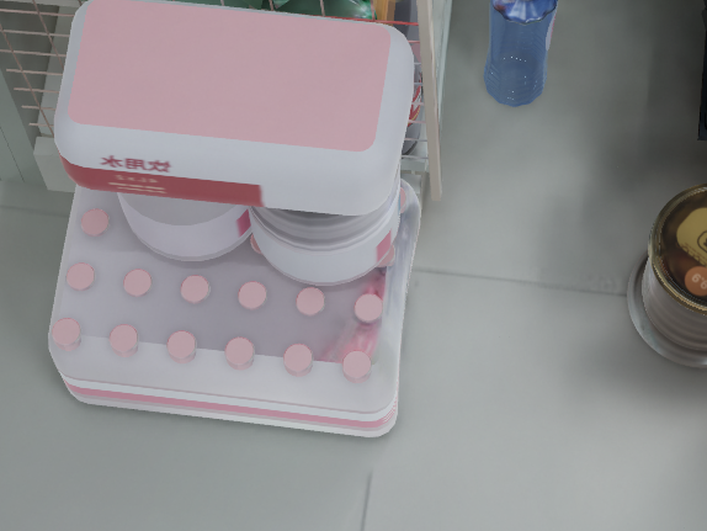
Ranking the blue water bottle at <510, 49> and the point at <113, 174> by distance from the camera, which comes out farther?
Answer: the blue water bottle at <510, 49>
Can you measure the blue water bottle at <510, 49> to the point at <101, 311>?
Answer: 0.57m
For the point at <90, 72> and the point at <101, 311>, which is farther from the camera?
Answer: the point at <101, 311>
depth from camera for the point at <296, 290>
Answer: 2.28m
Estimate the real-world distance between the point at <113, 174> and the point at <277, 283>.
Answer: 0.33m
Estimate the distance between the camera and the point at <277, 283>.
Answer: 2.28m
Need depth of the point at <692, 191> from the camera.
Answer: 2.35m
